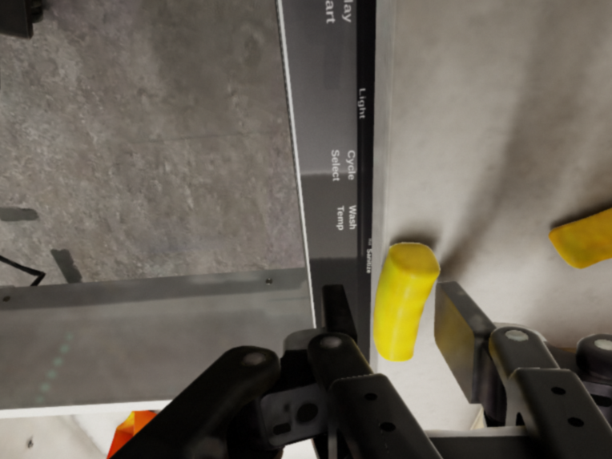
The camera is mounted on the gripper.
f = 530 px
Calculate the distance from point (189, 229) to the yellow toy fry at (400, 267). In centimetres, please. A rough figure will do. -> roughly 127cm
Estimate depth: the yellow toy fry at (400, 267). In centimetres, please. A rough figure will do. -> It's 16cm away.
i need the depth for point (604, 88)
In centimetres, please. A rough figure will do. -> I'd estimate 13cm.
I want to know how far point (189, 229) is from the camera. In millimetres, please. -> Maybe 1383mm.
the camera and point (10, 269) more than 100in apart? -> Nope.
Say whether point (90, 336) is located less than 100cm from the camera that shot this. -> Yep.
